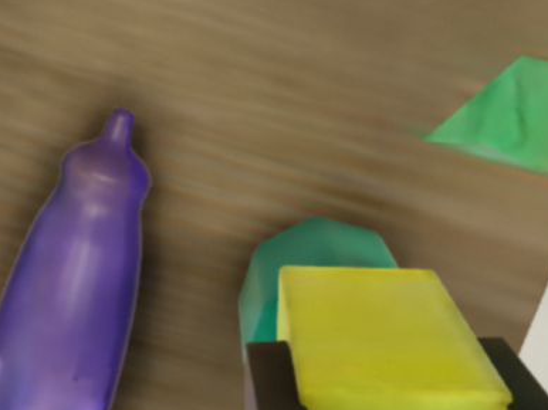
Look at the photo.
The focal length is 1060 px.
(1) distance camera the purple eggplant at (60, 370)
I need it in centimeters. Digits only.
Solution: 22.3
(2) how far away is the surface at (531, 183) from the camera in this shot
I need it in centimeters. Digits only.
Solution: 25.1
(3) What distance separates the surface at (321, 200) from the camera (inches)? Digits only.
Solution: 9.8
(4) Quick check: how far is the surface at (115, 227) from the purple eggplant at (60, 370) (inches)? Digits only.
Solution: 1.3
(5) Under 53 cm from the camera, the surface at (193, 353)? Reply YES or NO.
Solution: YES
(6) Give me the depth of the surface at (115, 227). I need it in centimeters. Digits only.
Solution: 22.6
